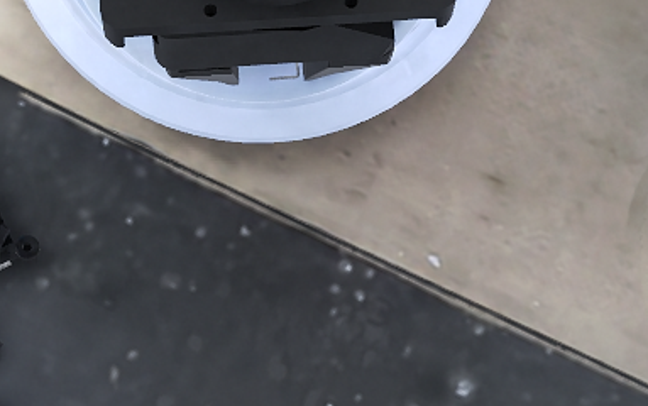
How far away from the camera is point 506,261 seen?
633mm

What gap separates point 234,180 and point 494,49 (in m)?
0.10

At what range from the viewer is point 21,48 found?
640mm

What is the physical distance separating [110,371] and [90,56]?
10.8cm

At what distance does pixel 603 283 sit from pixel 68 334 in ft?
0.61

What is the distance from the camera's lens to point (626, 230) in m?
0.64

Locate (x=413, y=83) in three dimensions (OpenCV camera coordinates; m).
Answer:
(0.031, -0.041, 0.614)

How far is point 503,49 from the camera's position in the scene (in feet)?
2.13

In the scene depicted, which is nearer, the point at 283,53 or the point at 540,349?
the point at 283,53

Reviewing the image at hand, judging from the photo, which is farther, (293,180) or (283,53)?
(293,180)

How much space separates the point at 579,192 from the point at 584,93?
0.04m

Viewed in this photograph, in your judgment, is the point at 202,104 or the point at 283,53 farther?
the point at 202,104

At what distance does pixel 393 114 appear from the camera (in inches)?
25.25

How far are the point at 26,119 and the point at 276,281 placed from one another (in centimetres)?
10.5

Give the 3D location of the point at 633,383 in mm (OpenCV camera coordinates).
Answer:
(109, 63, 631)

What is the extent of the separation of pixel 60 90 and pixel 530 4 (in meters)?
0.17

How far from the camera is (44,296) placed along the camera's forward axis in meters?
0.63

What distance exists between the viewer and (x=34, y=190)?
0.63 m

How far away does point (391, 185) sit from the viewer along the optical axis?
63.6 centimetres

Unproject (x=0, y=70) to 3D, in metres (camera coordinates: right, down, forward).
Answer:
(-0.114, -0.047, 0.638)

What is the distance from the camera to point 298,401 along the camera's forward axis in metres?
0.62
